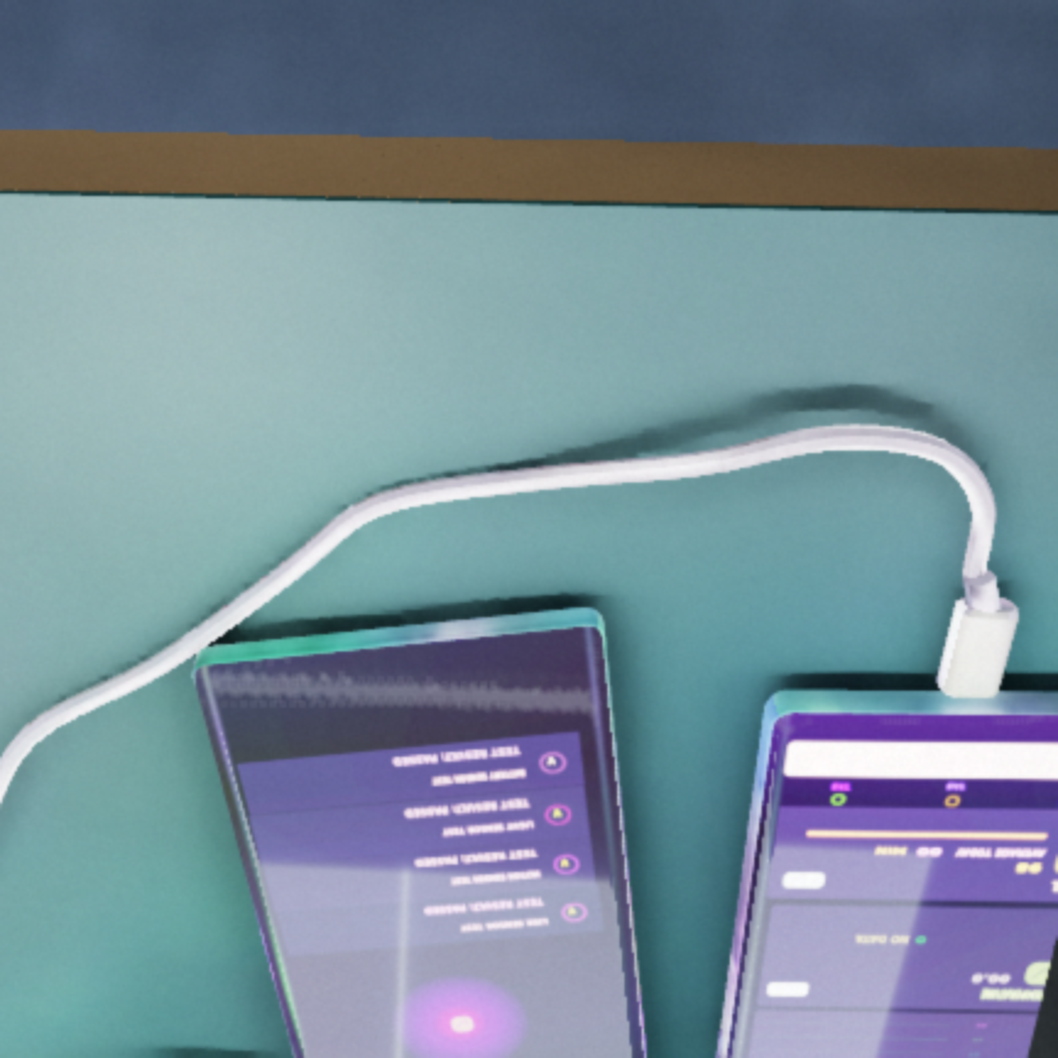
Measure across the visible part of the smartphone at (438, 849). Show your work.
Physical size ≈ 7.3 cm
Opposite edges: (242, 869), (624, 831)
Size in the image = √((624 − 242)² + (869 − 831)²) = 384 px
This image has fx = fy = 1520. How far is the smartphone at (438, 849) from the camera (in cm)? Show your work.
Depth = focal length × physical size / size in the image = 1520 × 7.3 / 384 = 28.9 cm
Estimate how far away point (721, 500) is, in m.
0.257
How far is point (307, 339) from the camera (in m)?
0.245
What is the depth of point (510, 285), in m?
0.239
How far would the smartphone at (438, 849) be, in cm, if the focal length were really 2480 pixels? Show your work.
Depth = focal length × physical size / size in the image = 2480 × 7.3 / 384 = 47.1 cm
